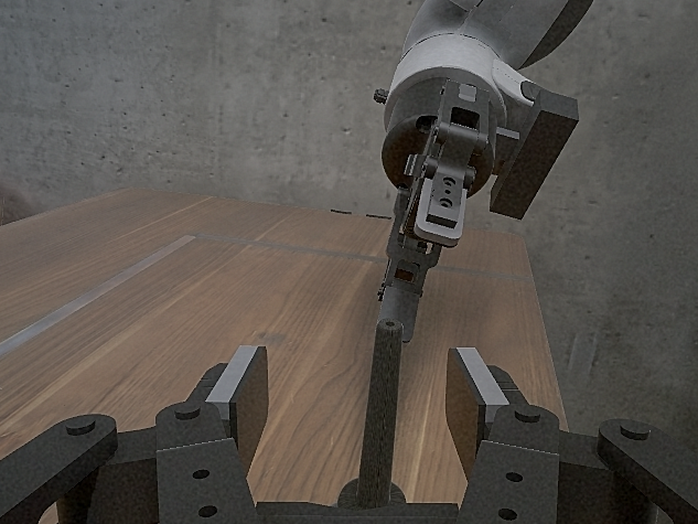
Q1. Tell me if the black air blower at column 380, row 428 is nearer to the camera than 59 mm.
A1. no

Q2. Kindly provide the distance between pixel column 95, row 146 and the black air blower at column 380, row 428.
A2. 1098 mm

Q3. Range to pixel column 473, row 164?
A3. 365 mm

